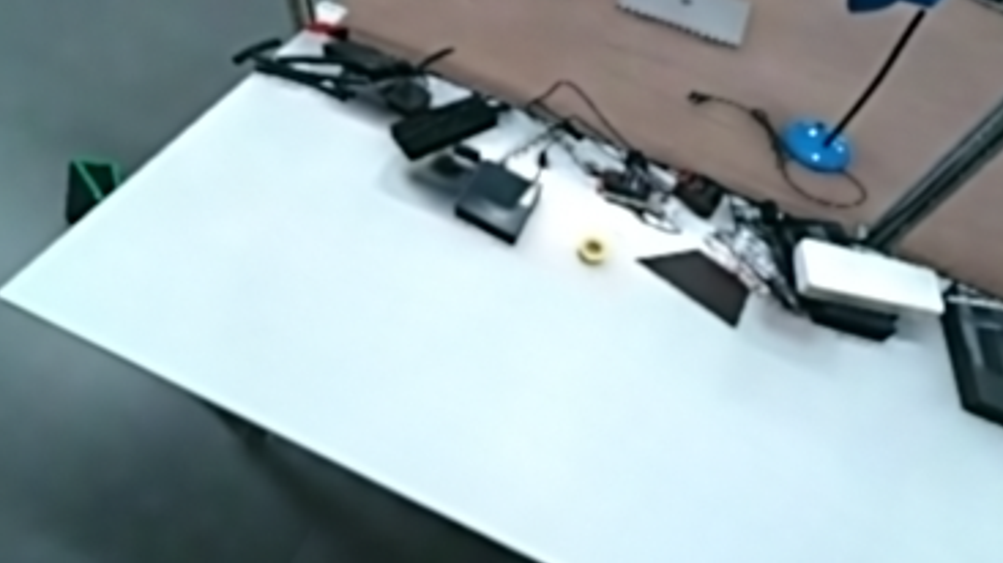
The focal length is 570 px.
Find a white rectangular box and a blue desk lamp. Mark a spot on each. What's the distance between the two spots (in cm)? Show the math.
White rectangular box: pixel (875, 288), depth ≈ 89.4 cm
Blue desk lamp: pixel (821, 146), depth ≈ 113.5 cm
Offset in the image plane ≈ 28.1 cm
Depth offset = 113.5 - 89.4 = 24.1 cm
Total distance = √(offset in the image plane² + depth offset²) = √(28.1² + 24.1²) = 37.0 cm
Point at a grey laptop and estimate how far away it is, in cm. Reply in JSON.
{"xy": [711, 12], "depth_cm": 137.5}
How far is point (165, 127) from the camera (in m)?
1.885
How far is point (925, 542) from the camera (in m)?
0.761
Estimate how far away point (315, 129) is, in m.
1.010
